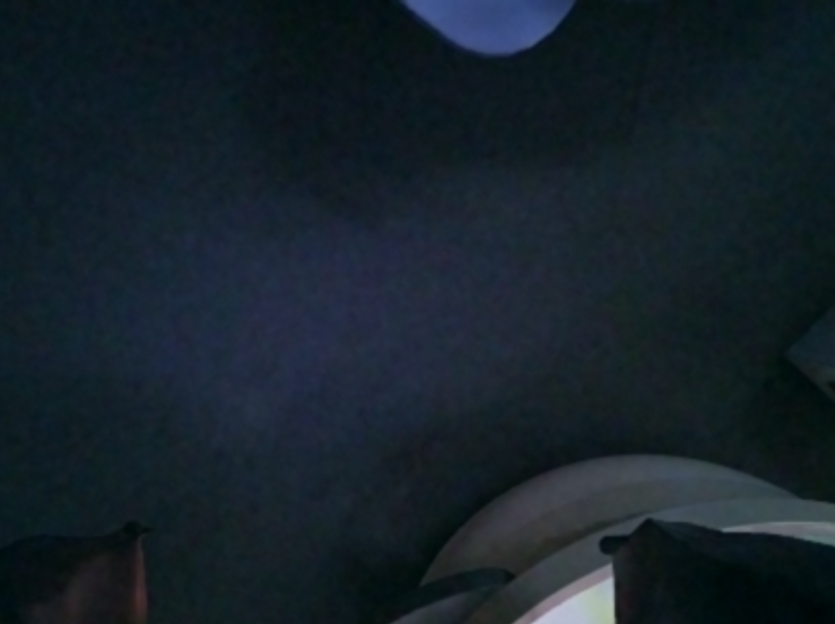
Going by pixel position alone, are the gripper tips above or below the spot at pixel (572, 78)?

below

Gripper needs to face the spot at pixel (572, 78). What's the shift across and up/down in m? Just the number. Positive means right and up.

[0.046, 0.054]

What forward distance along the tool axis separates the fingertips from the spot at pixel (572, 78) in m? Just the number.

0.095

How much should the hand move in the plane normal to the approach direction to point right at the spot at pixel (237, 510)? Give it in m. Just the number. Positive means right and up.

[-0.026, -0.042]

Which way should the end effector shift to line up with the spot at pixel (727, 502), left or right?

right

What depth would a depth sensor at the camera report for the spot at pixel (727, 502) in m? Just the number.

0.113

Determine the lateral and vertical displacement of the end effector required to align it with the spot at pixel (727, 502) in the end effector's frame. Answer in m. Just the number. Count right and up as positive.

[0.058, -0.012]

